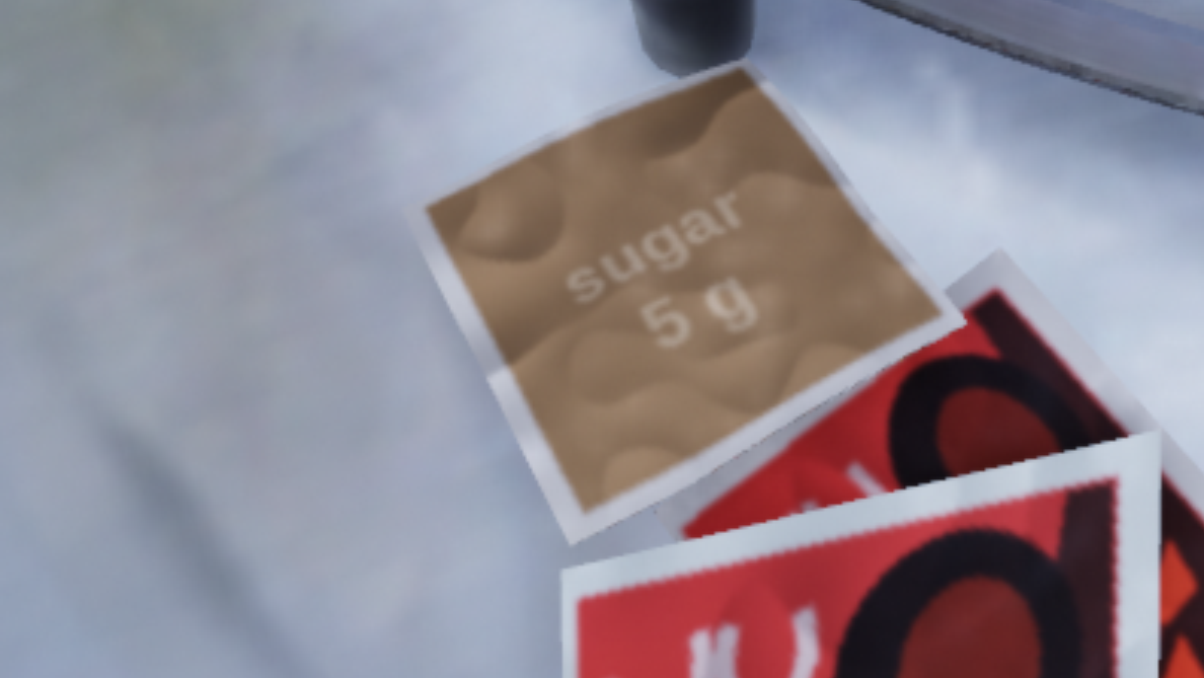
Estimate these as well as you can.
<question>How much jaw opening does the brown packet at (603, 326) require? Tell me briefly.</question>
<answer>roughly 4.5 centimetres</answer>
